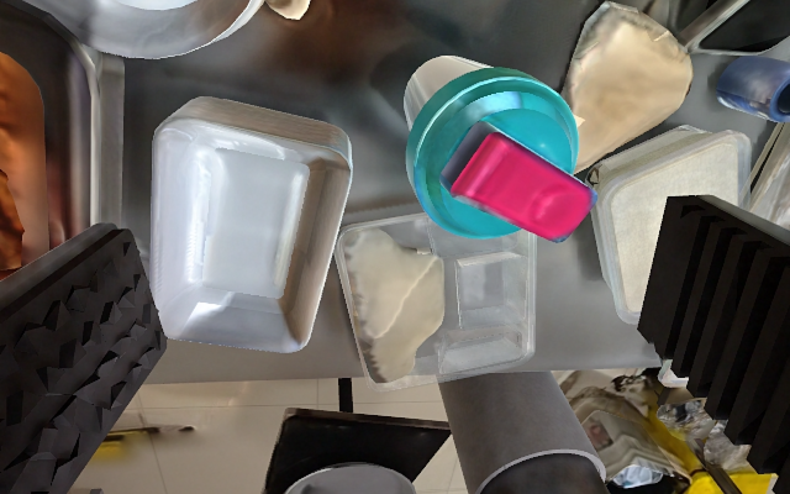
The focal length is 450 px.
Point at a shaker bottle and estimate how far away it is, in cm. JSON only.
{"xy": [503, 167], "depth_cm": 21.6}
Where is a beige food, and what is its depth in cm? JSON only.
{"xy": [412, 298], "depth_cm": 42.4}
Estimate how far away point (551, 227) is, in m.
0.24
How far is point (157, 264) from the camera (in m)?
0.29
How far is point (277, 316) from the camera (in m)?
0.36
